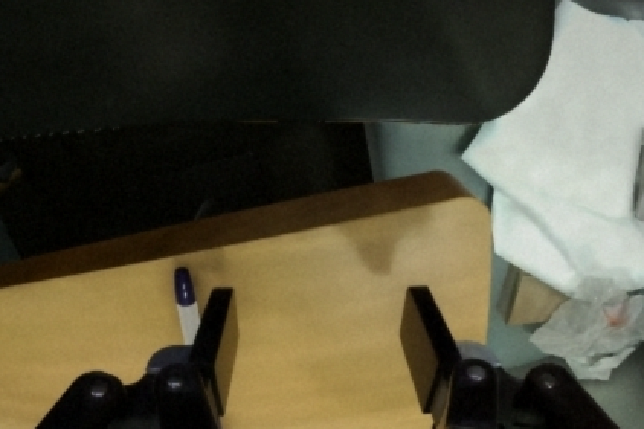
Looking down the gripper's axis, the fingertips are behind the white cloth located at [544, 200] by 27.4 centimetres.
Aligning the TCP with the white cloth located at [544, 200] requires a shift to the right.
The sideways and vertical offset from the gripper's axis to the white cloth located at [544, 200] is 29.1 centimetres right and 6.8 centimetres down.
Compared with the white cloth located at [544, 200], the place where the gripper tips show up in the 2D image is lower.
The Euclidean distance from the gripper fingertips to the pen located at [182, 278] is 5.2 centimetres.
